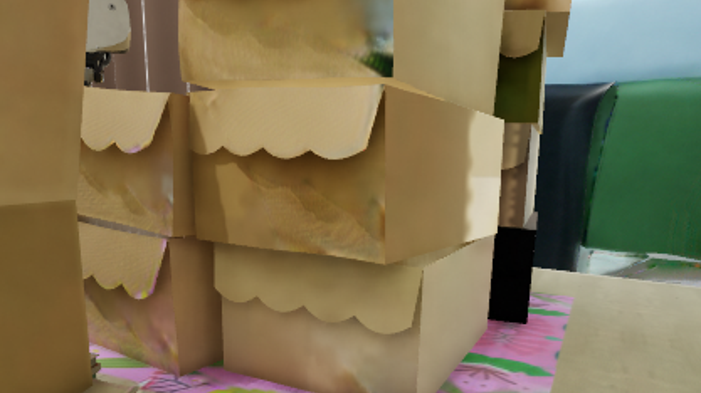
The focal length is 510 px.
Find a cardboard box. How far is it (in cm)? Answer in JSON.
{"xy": [363, 205], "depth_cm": 20.0}
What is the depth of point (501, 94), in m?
0.342
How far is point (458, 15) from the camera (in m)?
0.245
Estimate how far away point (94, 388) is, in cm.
19.6
